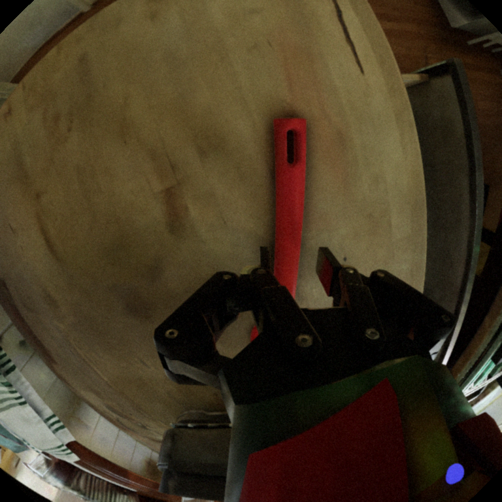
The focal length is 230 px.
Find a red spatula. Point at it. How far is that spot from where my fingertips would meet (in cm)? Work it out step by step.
Where the fingertips would meet: at (293, 257), depth ≈ 17.0 cm
Red spatula: at (286, 204), depth ≈ 16.4 cm
Forward = object depth - fingertip depth = 16.4 - 17.0 = -0.6 cm
Right of the fingertips ≈ -0.6 cm
Down from the fingertips ≈ -3.8 cm
Total distance = sqrt(forward^2 + right^2 + down^2) = sqrt((-0.6)^2 + (-0.6)^2 + (-3.8)^2) = 3.9 cm
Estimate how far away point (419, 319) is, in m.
0.080
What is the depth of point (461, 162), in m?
0.204
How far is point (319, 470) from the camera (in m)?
0.022
